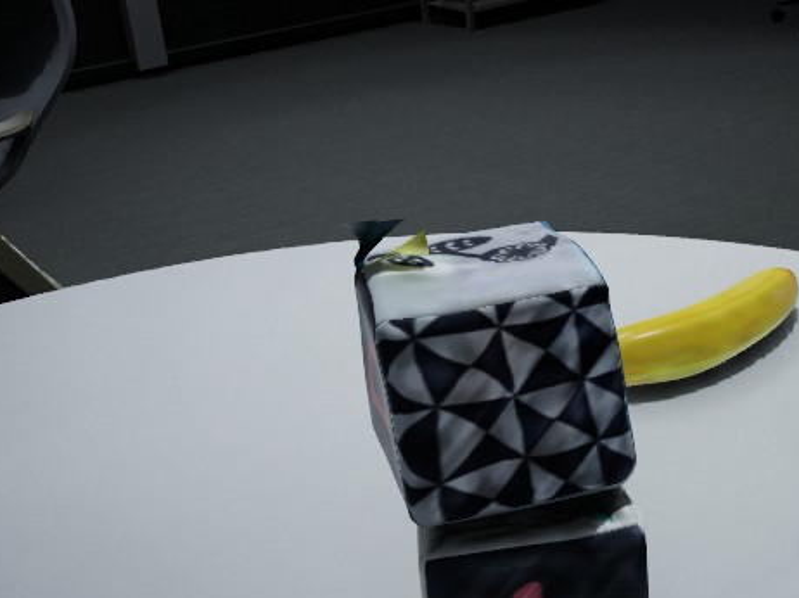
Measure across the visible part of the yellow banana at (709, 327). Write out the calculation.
Physical size ≈ 3.4 cm
Opposite edges: (699, 302), (723, 360)
Size in the image = sqrt((723 - 699)^2 + (360 - 302)^2) = 63 px
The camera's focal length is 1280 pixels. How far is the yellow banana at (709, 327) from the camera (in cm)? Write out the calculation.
Distance from the camera = focal length * physical size / size in the image = 1280 * 3.4 / 63 = 69.1 cm
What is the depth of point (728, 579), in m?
0.53
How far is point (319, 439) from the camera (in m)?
0.68
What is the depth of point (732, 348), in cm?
69.7
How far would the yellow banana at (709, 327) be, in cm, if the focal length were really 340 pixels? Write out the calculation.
Distance from the camera = focal length * physical size / size in the image = 340 * 3.4 / 63 = 18.3 cm
